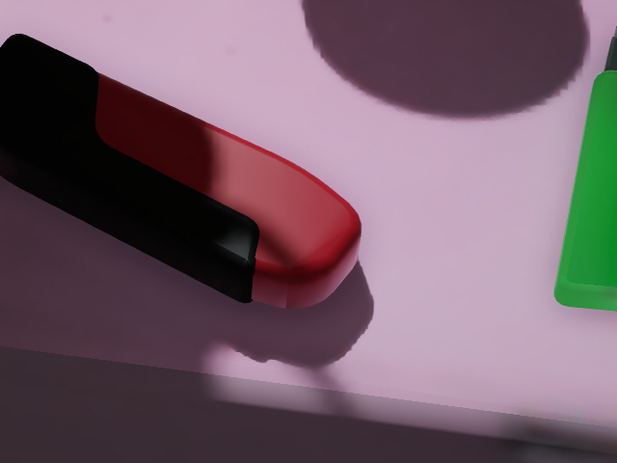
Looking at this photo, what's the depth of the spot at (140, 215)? 0.547 m
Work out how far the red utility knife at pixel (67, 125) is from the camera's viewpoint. 0.558 m
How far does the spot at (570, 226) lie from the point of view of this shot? 0.561 m
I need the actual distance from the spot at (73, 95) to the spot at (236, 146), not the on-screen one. 0.040 m
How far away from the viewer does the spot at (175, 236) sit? 0.545 m
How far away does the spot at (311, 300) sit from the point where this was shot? 0.549 m
